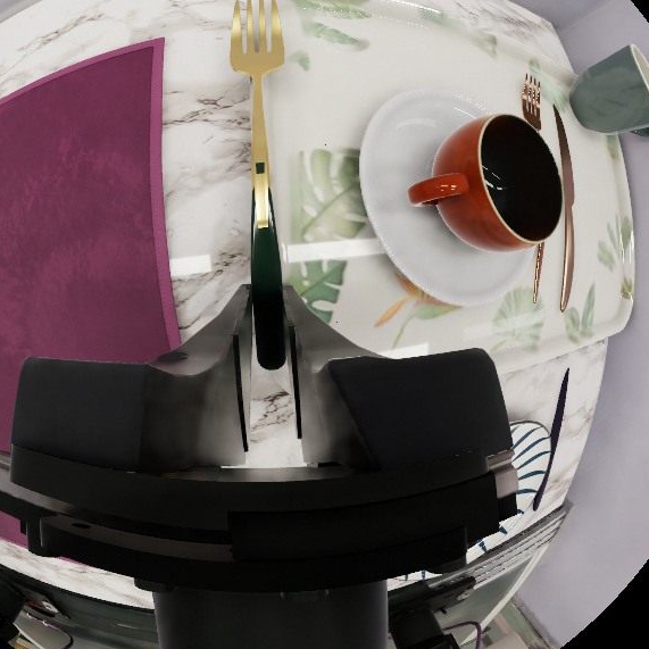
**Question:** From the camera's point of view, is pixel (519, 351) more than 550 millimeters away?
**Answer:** No

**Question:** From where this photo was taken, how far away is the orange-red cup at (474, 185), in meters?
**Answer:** Roughly 0.131 meters

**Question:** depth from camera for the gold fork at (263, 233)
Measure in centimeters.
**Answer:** Roughly 13.8 centimeters

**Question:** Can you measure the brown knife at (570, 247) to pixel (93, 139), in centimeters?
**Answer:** Roughly 40.5 centimeters

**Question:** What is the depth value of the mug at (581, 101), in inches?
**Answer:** Roughly 7.5 inches

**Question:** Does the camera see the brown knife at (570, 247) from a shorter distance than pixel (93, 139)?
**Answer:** No

